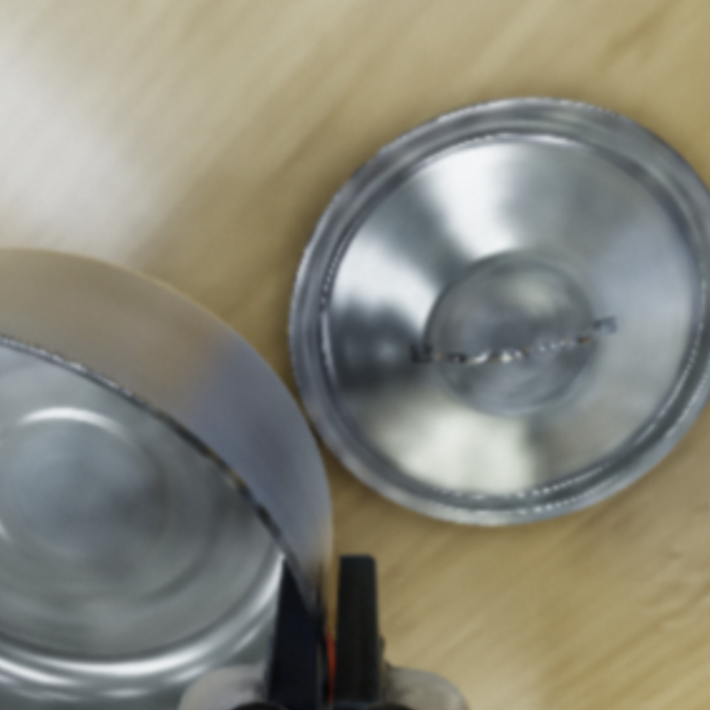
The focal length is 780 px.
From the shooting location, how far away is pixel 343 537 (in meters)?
0.244

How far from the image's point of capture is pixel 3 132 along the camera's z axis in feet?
0.666

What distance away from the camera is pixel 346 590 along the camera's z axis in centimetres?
12.3

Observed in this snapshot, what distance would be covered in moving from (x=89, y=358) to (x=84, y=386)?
0.060 m

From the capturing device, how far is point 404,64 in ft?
0.646

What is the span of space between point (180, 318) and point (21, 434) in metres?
0.057

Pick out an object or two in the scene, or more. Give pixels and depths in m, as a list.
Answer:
- pot lid (545, 366): 0.219 m

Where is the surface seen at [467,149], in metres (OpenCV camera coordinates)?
(0.028, -0.051, 0.200)

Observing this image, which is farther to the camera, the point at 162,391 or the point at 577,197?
the point at 577,197

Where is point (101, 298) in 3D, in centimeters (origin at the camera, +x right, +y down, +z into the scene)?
(-4.0, -0.9, 12.5)

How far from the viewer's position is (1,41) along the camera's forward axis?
196 millimetres

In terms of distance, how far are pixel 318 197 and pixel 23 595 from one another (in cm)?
12.2

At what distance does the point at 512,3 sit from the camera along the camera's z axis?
0.192m

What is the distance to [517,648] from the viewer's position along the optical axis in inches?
10.17

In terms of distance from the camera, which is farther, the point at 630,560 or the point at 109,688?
the point at 630,560

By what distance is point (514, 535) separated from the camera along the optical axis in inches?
9.57

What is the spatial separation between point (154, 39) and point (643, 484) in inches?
7.26
